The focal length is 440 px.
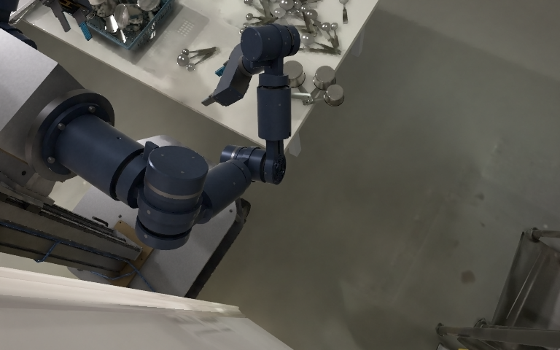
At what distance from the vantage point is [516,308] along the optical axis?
166.4 cm

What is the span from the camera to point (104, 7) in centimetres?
136.3

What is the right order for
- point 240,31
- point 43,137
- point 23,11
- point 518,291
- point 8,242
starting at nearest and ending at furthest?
1. point 43,137
2. point 8,242
3. point 240,31
4. point 23,11
5. point 518,291

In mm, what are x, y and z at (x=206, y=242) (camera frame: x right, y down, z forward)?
(-254, 234, 1534)

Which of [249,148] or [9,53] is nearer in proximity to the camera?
[9,53]

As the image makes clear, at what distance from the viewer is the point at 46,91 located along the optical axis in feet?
2.375

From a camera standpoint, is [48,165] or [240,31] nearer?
[48,165]

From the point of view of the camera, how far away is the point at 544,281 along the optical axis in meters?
1.682

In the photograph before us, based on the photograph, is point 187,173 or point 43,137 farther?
point 43,137

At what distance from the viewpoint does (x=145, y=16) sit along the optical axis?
141.8cm

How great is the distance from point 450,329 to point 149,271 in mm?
1049

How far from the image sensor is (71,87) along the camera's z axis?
0.767 meters

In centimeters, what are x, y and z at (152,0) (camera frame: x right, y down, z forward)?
(-40.4, -55.1, 139.7)

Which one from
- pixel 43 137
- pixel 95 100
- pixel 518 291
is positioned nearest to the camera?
pixel 43 137

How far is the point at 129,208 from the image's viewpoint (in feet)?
5.258

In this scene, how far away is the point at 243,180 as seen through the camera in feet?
2.970

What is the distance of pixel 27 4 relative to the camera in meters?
1.471

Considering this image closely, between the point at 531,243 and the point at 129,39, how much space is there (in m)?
1.656

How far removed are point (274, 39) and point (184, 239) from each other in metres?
0.411

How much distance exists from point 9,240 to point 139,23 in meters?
0.764

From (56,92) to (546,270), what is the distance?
176.1 cm

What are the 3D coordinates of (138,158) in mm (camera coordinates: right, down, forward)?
(-228, -26, 714)

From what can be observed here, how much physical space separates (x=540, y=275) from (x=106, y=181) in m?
1.651
